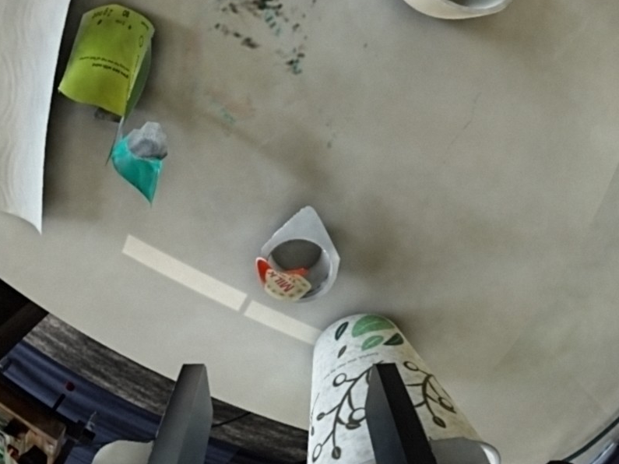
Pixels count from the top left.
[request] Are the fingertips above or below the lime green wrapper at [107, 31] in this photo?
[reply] Below.
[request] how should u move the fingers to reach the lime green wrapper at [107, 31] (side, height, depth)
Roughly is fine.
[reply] Left 9 cm, then up 12 cm, then forward 10 cm.
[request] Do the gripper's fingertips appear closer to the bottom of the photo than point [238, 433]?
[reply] No.
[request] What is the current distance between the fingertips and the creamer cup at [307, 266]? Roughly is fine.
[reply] About 11 cm.
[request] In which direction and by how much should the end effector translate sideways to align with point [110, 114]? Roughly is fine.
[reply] Left 9 cm.
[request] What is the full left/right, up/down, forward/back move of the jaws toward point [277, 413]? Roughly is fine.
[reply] Left 1 cm, then down 13 cm, then forward 11 cm.
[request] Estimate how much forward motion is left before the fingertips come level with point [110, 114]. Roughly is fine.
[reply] About 9 cm.
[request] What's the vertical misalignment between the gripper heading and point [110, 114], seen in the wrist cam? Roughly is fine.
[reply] Up 7 cm.
